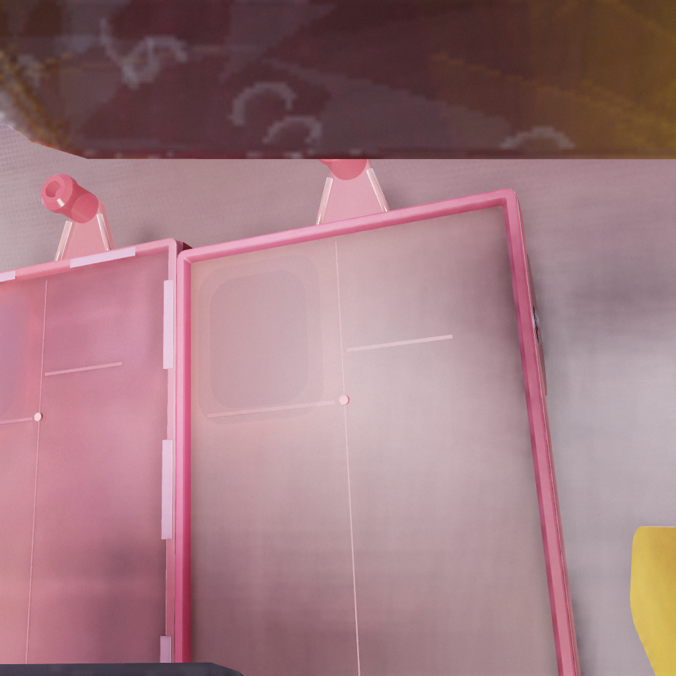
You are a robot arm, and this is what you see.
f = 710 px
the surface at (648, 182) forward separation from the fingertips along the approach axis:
2.9 inches
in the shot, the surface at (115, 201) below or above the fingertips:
above
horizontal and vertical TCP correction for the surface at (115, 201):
left 2.6 inches; up 2.3 inches
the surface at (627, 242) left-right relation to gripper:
right
